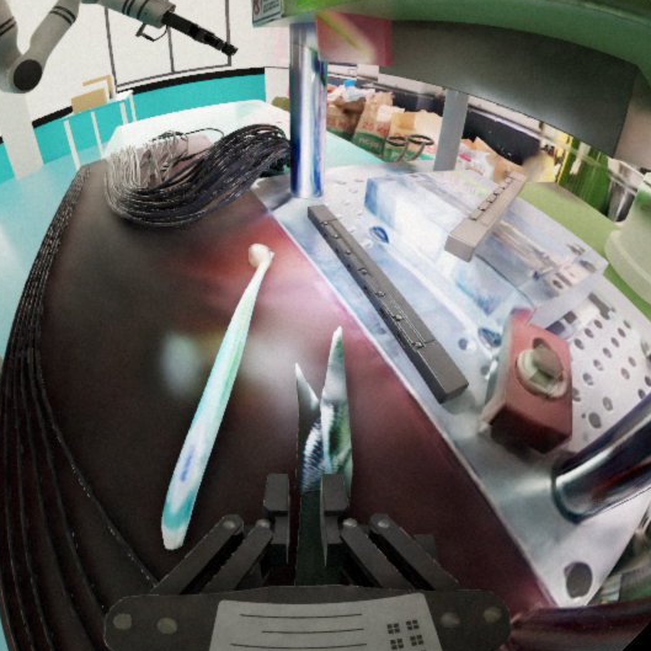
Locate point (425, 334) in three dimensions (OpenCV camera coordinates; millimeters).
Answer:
(60, 6, 191)

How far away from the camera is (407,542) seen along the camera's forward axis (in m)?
0.08

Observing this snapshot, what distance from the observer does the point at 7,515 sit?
0.09 metres

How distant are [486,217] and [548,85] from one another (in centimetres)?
10.2

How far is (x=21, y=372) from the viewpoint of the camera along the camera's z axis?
0.477 feet

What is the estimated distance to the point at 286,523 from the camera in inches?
3.40

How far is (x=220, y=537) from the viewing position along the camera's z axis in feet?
0.25

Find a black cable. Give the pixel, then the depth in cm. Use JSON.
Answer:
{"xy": [5, 364], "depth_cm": 14.7}

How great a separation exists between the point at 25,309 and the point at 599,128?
1.269 feet

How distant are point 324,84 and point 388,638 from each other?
0.35 meters

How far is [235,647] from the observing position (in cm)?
4.0

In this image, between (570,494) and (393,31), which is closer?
(570,494)

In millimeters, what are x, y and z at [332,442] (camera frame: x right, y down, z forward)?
(4, 48, 129)

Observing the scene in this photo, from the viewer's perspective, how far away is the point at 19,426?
12.2cm

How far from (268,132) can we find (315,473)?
294 millimetres

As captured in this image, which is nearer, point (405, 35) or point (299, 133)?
point (405, 35)

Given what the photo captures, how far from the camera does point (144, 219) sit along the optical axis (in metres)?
0.26

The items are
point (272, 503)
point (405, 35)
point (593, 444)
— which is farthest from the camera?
point (405, 35)
